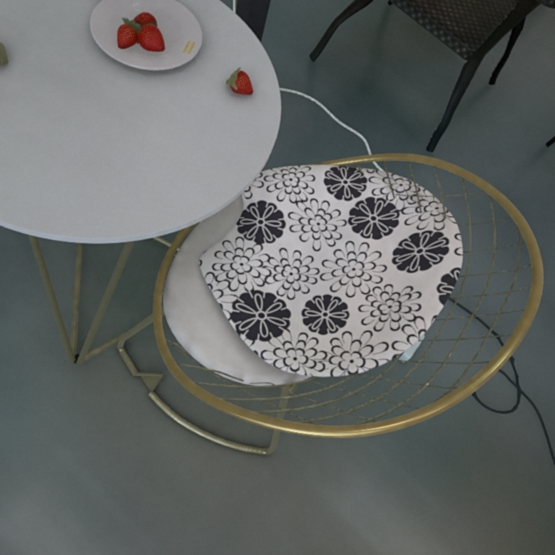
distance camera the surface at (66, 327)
approx. 1.166 metres
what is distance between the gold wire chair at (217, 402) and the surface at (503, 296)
approx. 1.252 metres
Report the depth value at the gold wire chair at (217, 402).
approx. 0.566 metres
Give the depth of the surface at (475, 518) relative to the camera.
approx. 1.211 metres
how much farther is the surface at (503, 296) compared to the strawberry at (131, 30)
approx. 0.869 metres
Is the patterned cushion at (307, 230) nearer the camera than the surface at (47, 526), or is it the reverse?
the patterned cushion at (307, 230)
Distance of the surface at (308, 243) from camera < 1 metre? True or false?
true
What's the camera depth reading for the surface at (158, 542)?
approx. 1.028 metres
